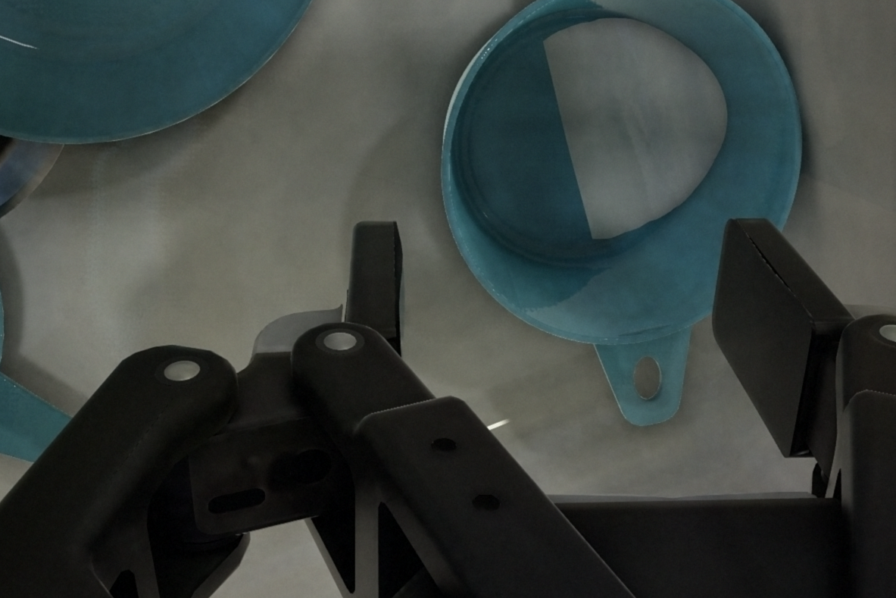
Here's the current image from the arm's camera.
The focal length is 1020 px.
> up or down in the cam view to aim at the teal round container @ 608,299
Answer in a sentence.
Head down to aim at the teal round container @ 608,299.
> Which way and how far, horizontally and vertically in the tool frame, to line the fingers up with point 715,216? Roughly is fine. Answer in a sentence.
The alignment correction needed for point 715,216 in the gripper frame is 7cm right and 4cm down.
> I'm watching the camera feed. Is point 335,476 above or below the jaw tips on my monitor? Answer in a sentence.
In the camera image, point 335,476 is below the jaw tips.
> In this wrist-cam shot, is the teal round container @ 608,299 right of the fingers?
Yes.
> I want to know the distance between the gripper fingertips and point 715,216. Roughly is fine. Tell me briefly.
Around 15cm, I'd say.
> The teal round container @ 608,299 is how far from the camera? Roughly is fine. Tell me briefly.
Approximately 30cm.
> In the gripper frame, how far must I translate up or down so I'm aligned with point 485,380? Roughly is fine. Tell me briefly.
Roughly 10cm down.
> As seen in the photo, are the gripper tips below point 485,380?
No.
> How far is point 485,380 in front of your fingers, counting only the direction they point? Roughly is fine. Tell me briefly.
13cm from the fingertips.
